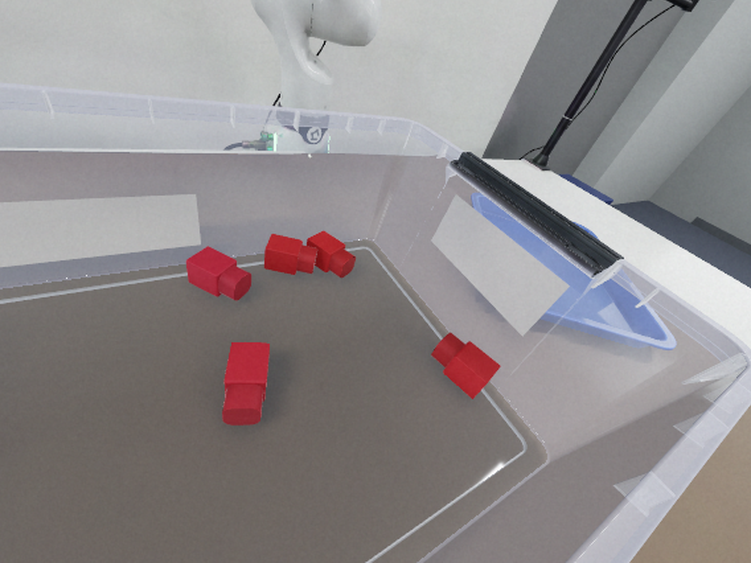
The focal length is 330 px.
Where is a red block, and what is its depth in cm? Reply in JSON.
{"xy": [242, 403], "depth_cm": 24.5}
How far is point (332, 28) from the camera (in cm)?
63.2
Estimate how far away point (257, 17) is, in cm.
98.5
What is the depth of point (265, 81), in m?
1.108
